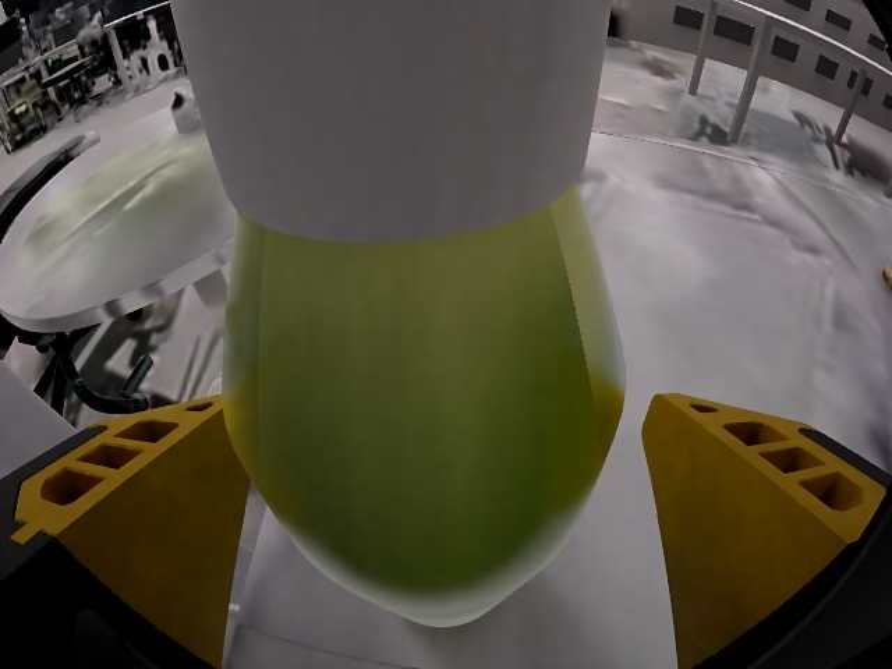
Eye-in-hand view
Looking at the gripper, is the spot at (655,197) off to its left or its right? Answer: right
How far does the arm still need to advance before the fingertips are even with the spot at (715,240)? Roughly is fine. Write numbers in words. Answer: ten inches
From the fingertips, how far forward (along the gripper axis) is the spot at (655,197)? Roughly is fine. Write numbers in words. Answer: thirteen inches
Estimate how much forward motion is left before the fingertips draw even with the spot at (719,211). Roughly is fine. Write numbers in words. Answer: twelve inches
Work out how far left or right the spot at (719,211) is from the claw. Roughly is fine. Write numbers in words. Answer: eleven inches right
